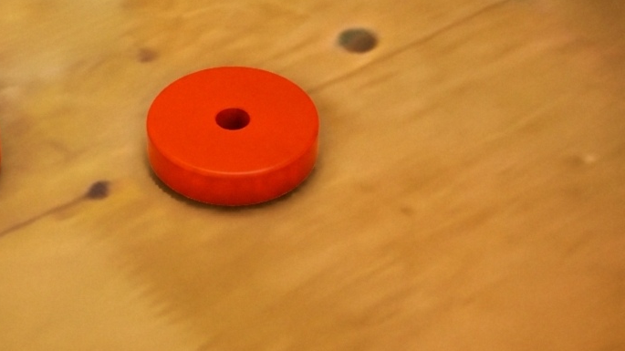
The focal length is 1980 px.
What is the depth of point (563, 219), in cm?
41.5
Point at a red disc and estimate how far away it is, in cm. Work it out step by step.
Pixel: (190, 133)
Edge pixels: (146, 136), (319, 136)
Size in the image = 319 - 146 = 173 px
Physical size ≈ 3.7 cm
Distance = focal length · physical size / size in the image = 1980 · 3.7 / 173 = 42.3 cm
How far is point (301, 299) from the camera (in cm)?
39.7
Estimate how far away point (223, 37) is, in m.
0.461
